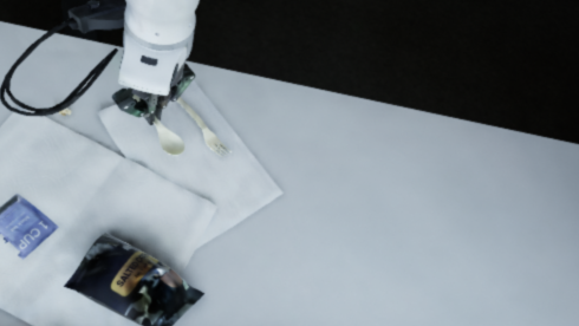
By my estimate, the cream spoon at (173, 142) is eighty-eight centimetres from the camera.
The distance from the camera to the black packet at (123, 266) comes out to seventy-five centimetres.
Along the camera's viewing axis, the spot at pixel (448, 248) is ninety-eight centimetres out.
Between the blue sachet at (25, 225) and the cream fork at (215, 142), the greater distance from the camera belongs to the cream fork.
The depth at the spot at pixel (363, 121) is one hundred seven centimetres.
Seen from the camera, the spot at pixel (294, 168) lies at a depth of ninety-seven centimetres.
